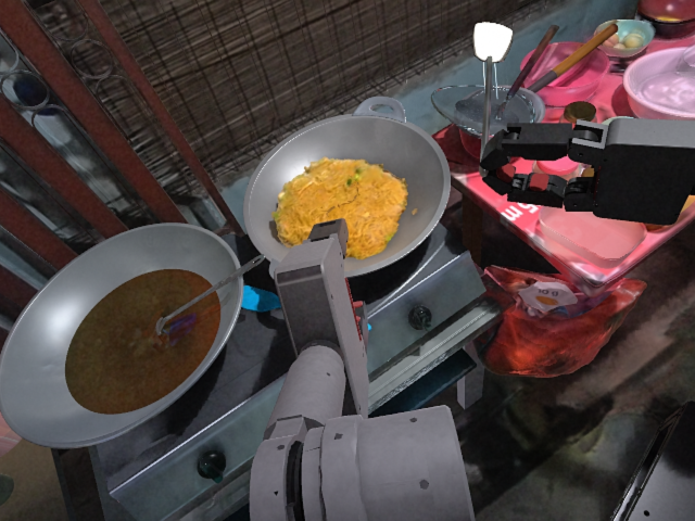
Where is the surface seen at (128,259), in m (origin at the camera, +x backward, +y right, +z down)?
(-0.878, -0.409, -0.001)

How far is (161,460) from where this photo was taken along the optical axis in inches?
28.34

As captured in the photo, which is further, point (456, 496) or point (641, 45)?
point (641, 45)

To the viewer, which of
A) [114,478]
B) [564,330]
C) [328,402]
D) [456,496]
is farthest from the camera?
[564,330]

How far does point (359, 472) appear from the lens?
217mm

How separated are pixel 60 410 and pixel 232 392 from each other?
0.254 metres

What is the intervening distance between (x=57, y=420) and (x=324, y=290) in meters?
0.557

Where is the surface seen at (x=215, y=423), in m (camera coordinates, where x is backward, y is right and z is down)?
(-0.735, -0.209, 0.260)

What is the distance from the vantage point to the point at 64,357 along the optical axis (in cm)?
79.9

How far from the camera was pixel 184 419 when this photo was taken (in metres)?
0.747

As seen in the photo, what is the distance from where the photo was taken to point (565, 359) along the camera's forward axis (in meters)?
0.875

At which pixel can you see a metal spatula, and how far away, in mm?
(485, 49), 881 mm

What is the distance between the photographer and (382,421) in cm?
24.0

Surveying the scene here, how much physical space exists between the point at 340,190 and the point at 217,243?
24.1 cm

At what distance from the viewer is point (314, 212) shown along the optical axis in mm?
835

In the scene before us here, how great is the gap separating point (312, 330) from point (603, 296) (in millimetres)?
802

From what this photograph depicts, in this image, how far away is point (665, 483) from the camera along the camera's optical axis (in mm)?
835

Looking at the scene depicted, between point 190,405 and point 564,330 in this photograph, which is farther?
point 564,330
